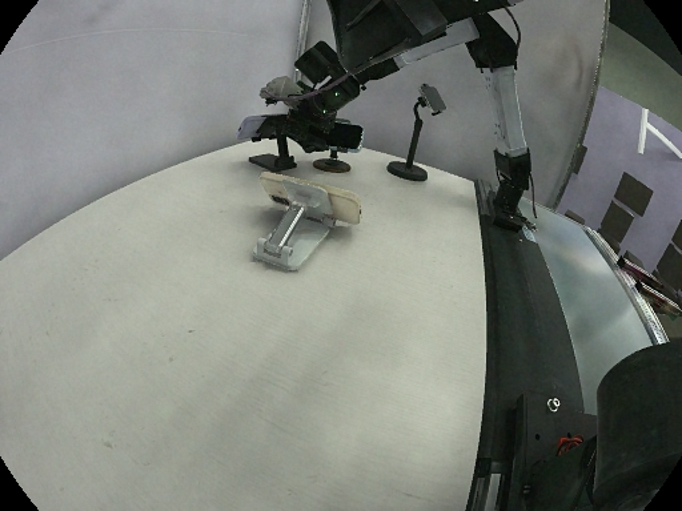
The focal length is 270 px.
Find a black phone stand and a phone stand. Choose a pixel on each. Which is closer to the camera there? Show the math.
Black phone stand: pixel (418, 172), depth ≈ 67.4 cm
Phone stand: pixel (299, 232), depth ≈ 37.1 cm
Compare the depths: 37.1 < 67.4
Closer to the camera: phone stand
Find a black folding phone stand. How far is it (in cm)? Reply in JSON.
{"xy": [271, 160], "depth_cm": 61.5}
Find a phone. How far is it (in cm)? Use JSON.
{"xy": [269, 182], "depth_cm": 36.2}
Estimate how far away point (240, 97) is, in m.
0.716
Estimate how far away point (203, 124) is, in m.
0.634
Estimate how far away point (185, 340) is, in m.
0.214
